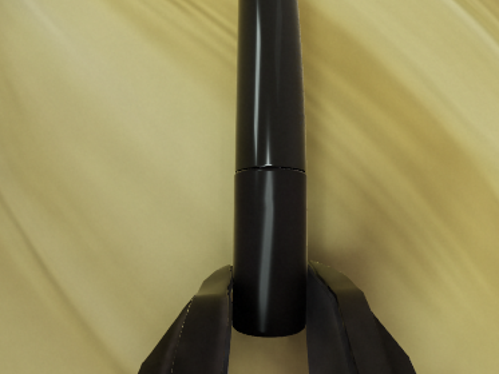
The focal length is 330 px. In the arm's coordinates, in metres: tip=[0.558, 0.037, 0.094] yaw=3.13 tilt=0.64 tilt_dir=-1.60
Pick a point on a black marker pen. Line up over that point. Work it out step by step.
Black marker pen: at (269, 12)
Where the gripper would land: (262, 266)
Offset right in the picture ≈ 0.000 m
Offset up in the picture ≈ 0.065 m
Picture right, in the arm's axes = (cos(yaw), sin(yaw)) = (cos(3.13), sin(3.13)) = (-1.000, 0.012)
Picture up, in the arm's axes = (-sin(yaw), cos(yaw)) = (-0.012, -1.000)
Move = offset right × picture right + offset up × picture up = 0.000 × (-1.000, 0.012) + 0.065 × (-0.012, -1.000) = (-0.001, -0.065) m
Target = tip + move = (0.558, 0.037) + (-0.001, -0.065) = (0.557, -0.028) m
Length of the move = √((-0.001)² + (-0.065)²) = 0.065 m
Lined up before moving (within 0.02 m)? 0.065 ≥ 0.02, so no
